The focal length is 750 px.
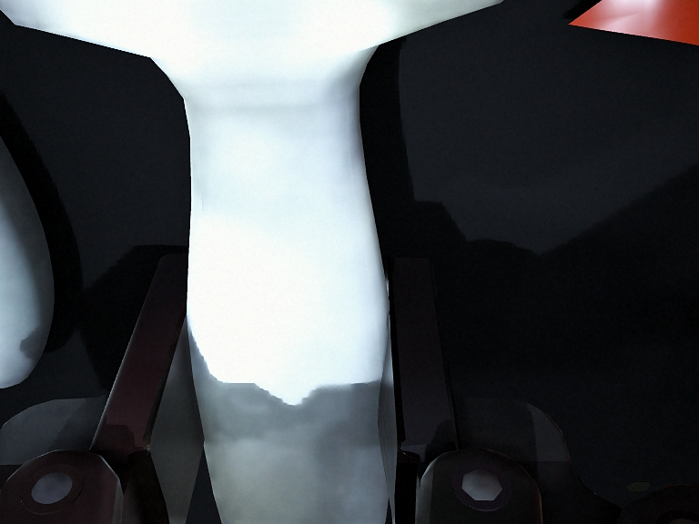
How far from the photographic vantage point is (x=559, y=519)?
0.076m

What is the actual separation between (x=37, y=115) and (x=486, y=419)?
0.293 ft

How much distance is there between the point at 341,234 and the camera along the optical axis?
88 mm

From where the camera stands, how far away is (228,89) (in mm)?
74

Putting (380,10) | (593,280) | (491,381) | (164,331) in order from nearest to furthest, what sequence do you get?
(380,10) → (164,331) → (593,280) → (491,381)

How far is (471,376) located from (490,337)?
0.52 inches

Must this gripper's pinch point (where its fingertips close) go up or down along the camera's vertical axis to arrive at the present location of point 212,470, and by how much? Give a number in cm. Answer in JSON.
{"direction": "down", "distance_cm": 2.5}

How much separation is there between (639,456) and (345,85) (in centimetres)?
15.3

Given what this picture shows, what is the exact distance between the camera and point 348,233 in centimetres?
8.8

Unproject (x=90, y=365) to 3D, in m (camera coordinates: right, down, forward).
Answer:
(-0.058, 0.023, 0.169)

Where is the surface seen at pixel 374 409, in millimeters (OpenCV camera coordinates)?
(3, 20, 104)

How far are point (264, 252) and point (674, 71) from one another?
0.246 feet

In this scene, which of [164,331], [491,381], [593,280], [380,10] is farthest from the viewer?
[491,381]

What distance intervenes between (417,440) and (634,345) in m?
0.098

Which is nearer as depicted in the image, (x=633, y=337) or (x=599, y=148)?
(x=599, y=148)

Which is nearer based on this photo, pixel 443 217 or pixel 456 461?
pixel 456 461

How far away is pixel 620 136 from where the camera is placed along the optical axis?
0.418 ft

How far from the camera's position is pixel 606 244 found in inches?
5.66

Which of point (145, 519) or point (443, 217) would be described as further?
point (443, 217)

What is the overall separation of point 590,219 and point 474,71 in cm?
3.9

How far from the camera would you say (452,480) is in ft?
0.242

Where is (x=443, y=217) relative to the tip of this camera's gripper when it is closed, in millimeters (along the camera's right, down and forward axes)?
(26, -15, 22)

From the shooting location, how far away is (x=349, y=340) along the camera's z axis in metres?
0.096

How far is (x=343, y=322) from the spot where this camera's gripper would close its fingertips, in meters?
0.024

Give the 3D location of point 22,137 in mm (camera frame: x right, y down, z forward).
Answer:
(-56, -21, 128)

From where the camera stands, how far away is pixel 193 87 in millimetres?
74

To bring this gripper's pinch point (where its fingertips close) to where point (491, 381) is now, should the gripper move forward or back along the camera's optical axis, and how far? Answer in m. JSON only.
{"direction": "forward", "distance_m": 0.055}
